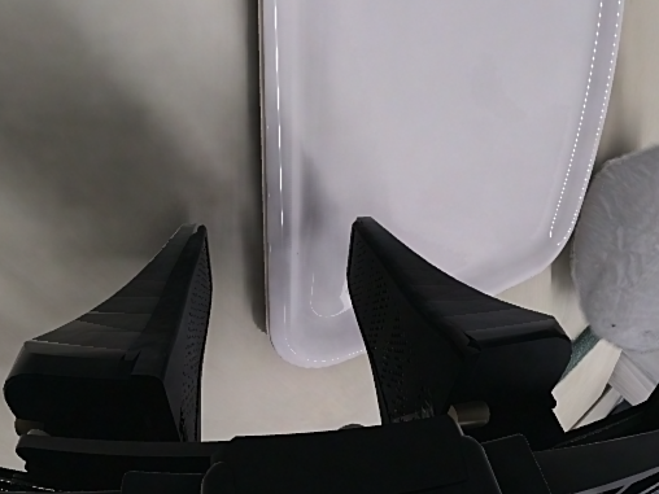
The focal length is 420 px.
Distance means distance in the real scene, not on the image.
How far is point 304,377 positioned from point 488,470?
0.569ft

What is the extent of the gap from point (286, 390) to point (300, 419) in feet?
0.103

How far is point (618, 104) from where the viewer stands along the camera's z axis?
22.3 cm

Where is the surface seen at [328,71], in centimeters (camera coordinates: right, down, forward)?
(0.0, -5.1, 11.7)

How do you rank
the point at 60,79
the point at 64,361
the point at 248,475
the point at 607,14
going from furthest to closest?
the point at 607,14
the point at 60,79
the point at 64,361
the point at 248,475

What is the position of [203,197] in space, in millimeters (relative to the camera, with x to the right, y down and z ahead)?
(-38, -15, 123)

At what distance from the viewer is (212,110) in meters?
0.110

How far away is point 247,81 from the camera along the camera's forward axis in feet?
0.363

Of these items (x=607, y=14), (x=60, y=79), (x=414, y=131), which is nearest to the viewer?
(x=60, y=79)

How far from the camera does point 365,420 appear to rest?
0.250m

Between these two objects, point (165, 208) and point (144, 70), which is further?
point (165, 208)

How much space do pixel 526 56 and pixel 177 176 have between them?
0.479ft

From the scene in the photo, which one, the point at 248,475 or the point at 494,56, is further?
the point at 494,56

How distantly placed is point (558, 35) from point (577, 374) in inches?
21.05

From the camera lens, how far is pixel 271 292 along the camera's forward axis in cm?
13.6

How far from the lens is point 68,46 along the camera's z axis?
0.082 meters

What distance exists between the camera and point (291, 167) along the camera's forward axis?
0.384 ft

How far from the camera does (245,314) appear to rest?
6.13 inches

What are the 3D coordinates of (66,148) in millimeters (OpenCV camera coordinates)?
(-69, -26, 95)

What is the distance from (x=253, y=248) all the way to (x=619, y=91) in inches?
9.73

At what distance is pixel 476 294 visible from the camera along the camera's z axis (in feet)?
0.261

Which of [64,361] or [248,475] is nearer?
[248,475]

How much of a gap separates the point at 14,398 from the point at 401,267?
7.8 cm
